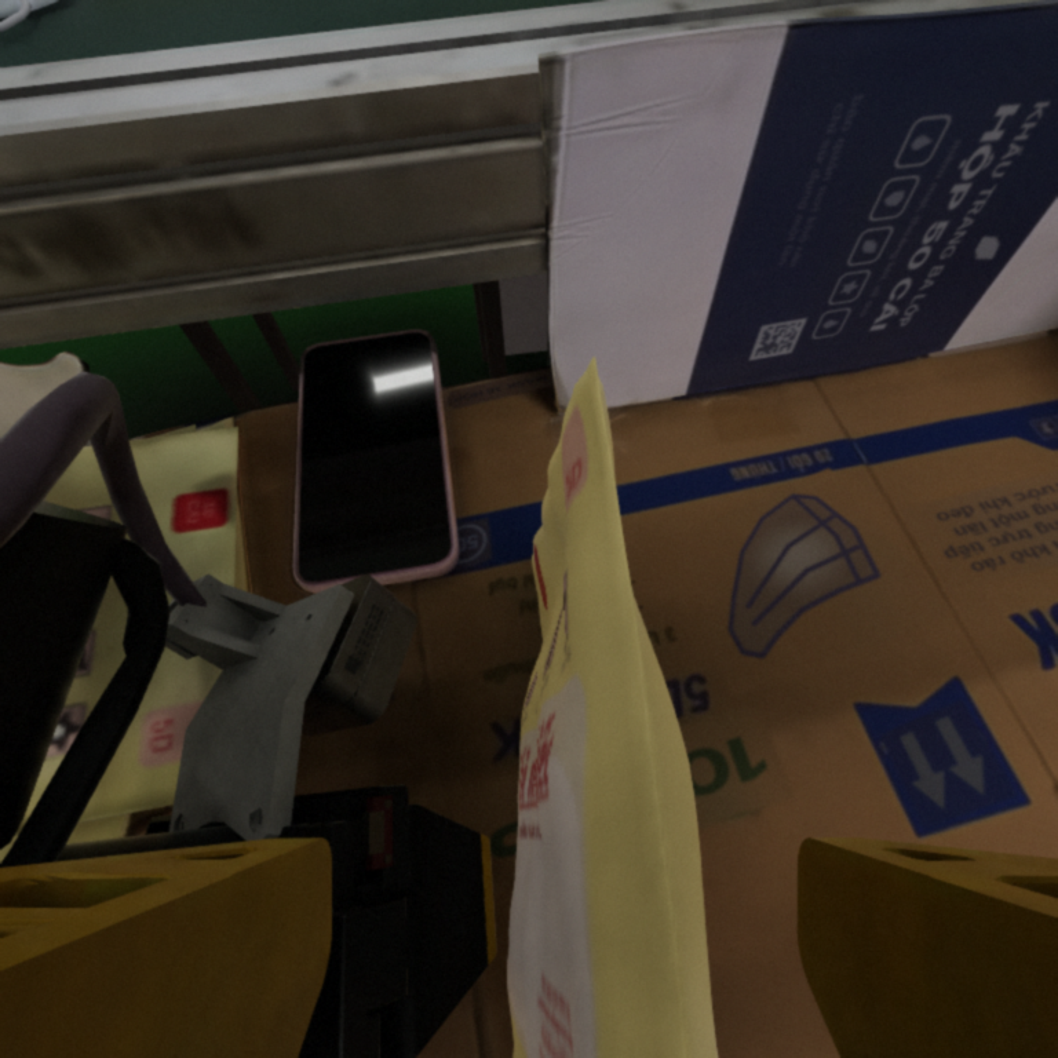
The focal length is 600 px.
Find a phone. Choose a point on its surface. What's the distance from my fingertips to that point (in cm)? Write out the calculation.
Where the fingertips would meet: pixel (559, 890), depth ≈ 6.5 cm
Phone: pixel (350, 408), depth ≈ 33.0 cm
Forward = object depth − fingertip depth = 33.0 − 6.5 = 26.5 cm
Right of the fingertips ≈ -10.2 cm
Down from the fingertips ≈ -10.6 cm
Total distance = √(forward² + right² + down²) = √(26.5² + (-10.2)² + (-10.6)²) = 30.3 cm
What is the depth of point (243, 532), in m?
0.294
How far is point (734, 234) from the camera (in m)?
0.252
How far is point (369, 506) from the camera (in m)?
0.299
